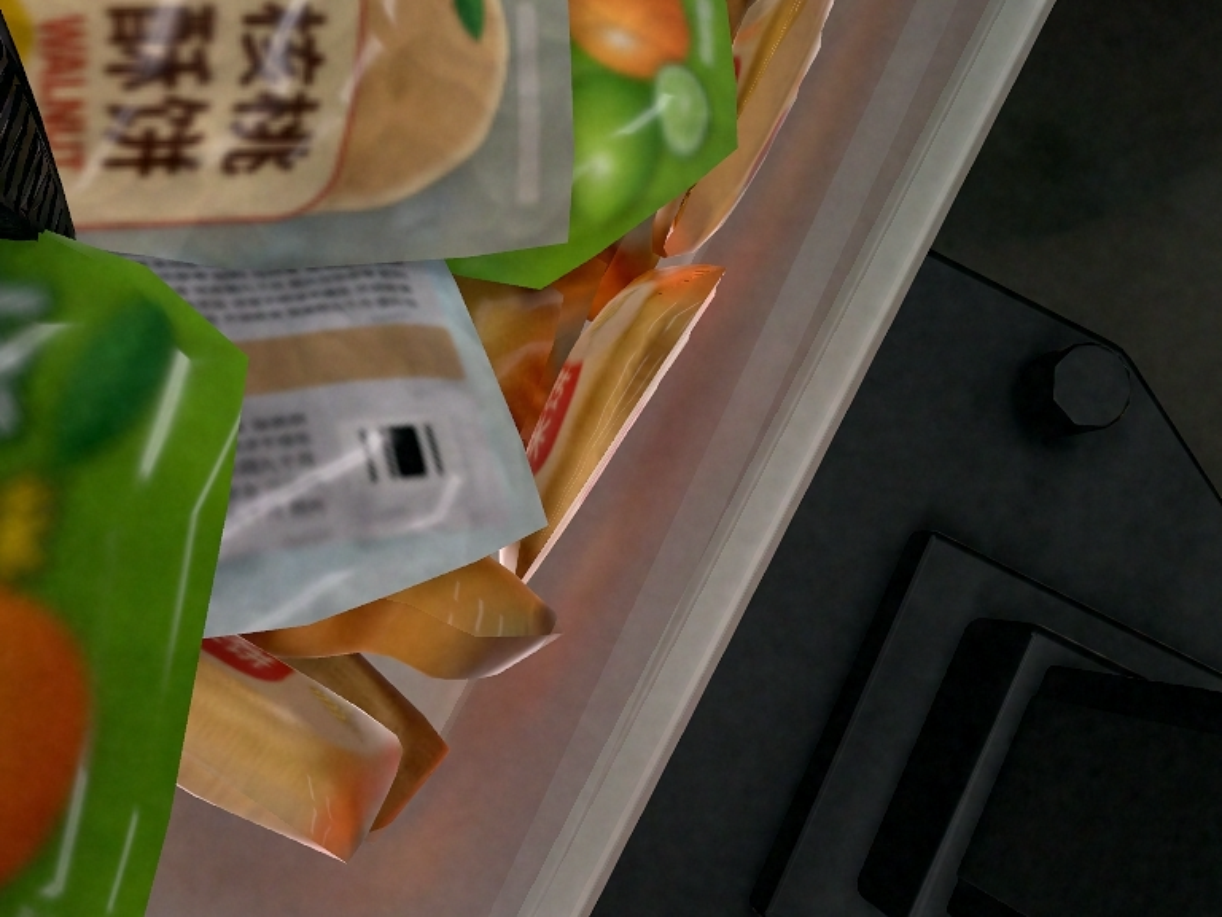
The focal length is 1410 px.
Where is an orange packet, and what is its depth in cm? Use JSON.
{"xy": [594, 381], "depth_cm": 32.0}
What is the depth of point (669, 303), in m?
0.316
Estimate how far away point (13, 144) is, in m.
0.158
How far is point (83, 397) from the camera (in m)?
0.161
